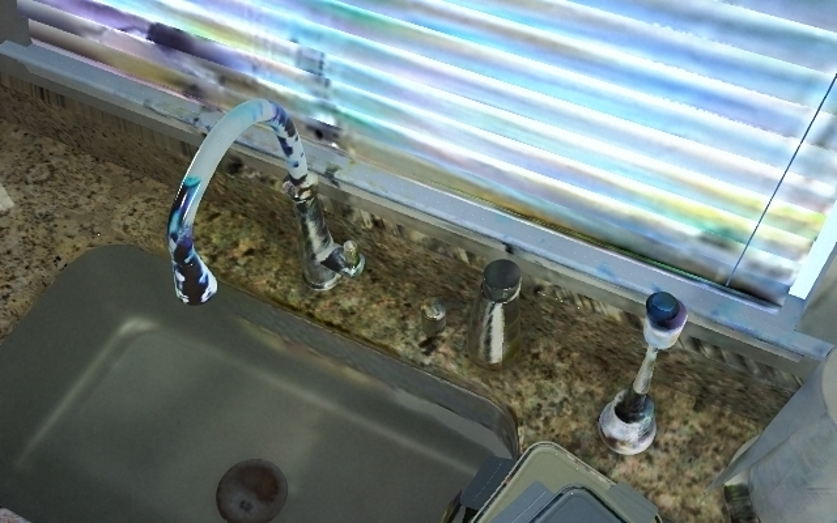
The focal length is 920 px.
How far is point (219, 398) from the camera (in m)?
1.516
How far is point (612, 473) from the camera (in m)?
1.161
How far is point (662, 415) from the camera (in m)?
1.202
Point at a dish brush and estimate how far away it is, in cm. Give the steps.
Pixel: (615, 417)
Opposite edges: (601, 414), (656, 430)
Apparent span = √((656 - 601)² + (430 - 414)²) = 57 px
Actual span ≈ 7.0 cm
Depth = focal length · actual span / apparent span = 920 · 7.0 / 57 = 113.0 cm
